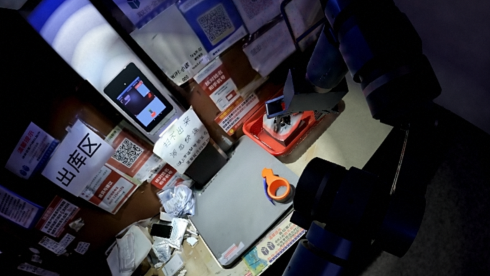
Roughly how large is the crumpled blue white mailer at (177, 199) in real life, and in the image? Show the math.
Real size ≈ 14.9 cm
Endpoints: (173, 189), (185, 216)
Size in the image = √((185 − 173)² + (216 − 189)²) = 30 px
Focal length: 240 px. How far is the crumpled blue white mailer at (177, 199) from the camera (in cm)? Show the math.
Depth = focal length × real size / size in the image = 240 × 14.9 / 30 = 119.2 cm
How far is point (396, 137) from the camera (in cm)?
114.9
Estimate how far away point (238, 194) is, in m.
1.06
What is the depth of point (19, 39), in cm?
45.1
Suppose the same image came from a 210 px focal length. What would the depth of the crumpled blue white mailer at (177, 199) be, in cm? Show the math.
Depth = focal length × real size / size in the image = 210 × 14.9 / 30 = 104.3 cm
